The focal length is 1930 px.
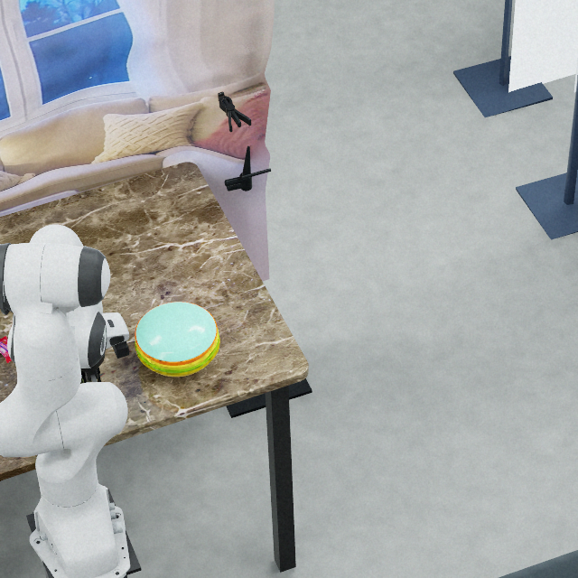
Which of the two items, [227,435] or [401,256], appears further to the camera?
[401,256]

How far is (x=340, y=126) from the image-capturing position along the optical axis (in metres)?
5.63

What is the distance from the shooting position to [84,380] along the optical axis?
387.8cm

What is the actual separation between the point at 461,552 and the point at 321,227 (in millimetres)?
1143

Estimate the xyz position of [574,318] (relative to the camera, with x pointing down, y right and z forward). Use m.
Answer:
(0.077, 0.754, 5.102)

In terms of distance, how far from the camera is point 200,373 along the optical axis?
13.230ft

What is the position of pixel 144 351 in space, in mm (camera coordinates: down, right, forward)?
(129, -296, 3971)

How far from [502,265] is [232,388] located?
4.737 ft

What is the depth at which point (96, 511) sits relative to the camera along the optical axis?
12.021 ft

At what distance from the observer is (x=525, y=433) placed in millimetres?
4842

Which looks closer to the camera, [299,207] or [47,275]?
[47,275]

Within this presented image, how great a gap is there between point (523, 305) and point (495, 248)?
220 mm

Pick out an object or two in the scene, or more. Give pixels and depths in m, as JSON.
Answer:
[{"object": "orange band", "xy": [171, 363], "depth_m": 3.958}]

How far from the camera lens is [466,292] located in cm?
517.6

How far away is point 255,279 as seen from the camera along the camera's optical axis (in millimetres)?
4212

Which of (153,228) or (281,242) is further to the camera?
(281,242)

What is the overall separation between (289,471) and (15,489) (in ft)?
2.68

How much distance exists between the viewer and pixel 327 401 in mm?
4931
